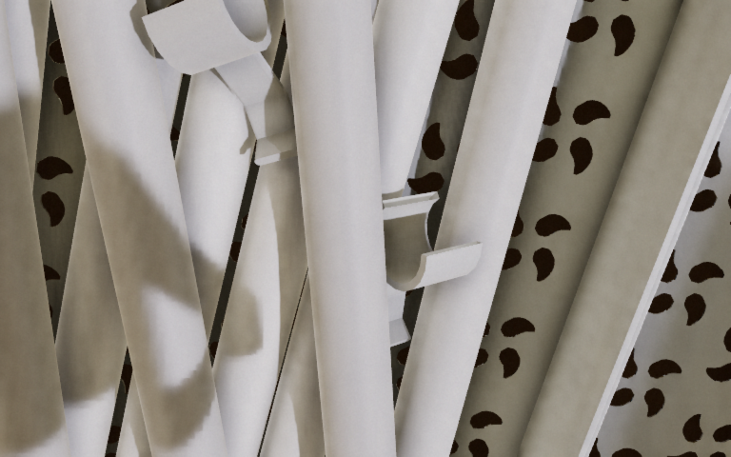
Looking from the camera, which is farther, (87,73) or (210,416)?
(210,416)

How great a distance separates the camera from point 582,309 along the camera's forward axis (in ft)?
0.535

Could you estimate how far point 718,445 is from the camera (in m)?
0.183

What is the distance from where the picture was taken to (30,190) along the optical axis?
13.9 cm

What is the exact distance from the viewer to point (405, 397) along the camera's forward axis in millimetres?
165

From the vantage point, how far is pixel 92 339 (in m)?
0.155

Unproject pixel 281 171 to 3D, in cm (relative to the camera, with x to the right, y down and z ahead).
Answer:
(-1.9, -1.3, 14.4)

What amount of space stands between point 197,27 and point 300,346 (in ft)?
0.261

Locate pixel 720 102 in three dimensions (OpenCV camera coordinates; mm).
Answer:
(69, -25, 125)

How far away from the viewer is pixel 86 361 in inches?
6.18

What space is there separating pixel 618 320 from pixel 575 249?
0.089 ft

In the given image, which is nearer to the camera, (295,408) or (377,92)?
(377,92)

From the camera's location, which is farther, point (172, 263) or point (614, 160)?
point (614, 160)

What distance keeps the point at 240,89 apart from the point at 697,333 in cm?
13.6

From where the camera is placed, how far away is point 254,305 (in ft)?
0.501

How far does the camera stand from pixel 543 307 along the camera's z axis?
0.559 feet

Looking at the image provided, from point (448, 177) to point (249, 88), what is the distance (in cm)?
5.5

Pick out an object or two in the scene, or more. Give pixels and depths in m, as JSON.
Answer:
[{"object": "small white hook", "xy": [228, 51], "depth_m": 0.120}, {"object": "white rod", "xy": [357, 235], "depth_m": 0.131}, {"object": "white tray", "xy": [713, 395], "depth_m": 0.179}]
